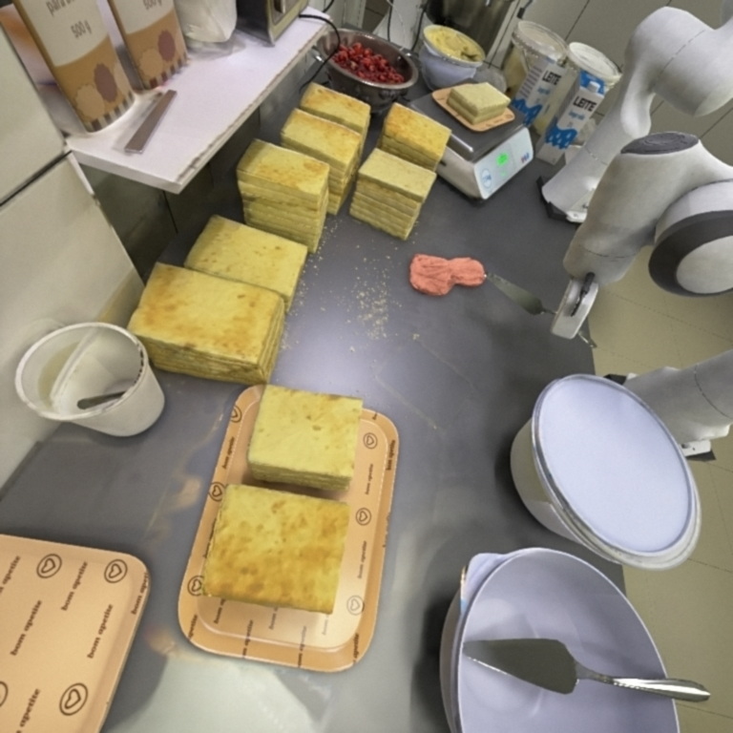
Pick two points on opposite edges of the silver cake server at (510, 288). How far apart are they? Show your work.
True size ~ 13.5 cm
Opposite edges: (485, 271), (544, 312)
Size in the image = sqrt((544 - 485)**2 + (312 - 271)**2) = 72 px
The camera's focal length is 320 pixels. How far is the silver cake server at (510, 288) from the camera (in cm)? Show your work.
Distance from the camera = focal length * true size / size in the image = 320 * 13.5 / 72 = 60.0 cm
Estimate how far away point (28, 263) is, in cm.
33.1
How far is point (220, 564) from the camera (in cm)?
33.0
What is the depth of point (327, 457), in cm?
41.2
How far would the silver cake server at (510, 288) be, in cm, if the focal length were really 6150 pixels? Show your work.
Distance from the camera = focal length * true size / size in the image = 6150 * 13.5 / 72 = 1153.1 cm
